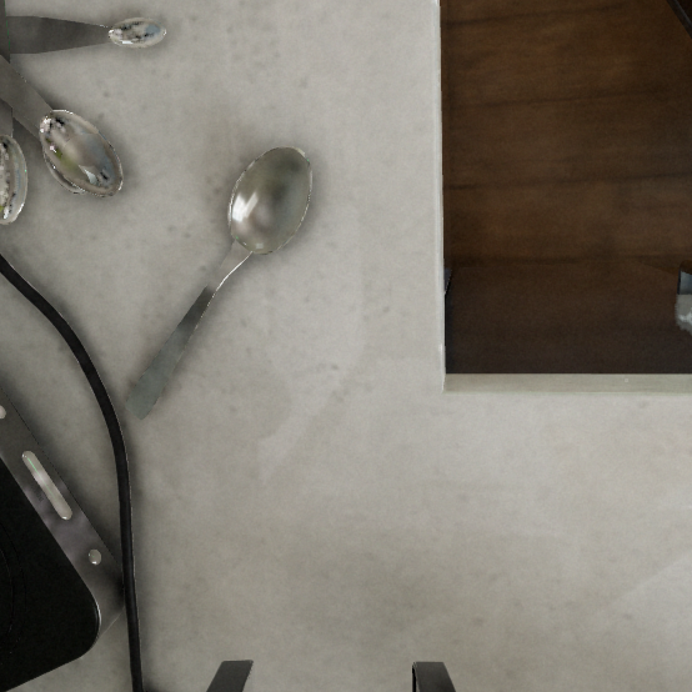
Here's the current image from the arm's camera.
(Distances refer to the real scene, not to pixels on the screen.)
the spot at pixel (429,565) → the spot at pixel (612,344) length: 22.7 centimetres.
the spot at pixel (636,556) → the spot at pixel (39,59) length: 37.1 centimetres.
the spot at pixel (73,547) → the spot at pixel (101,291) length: 13.3 centimetres.
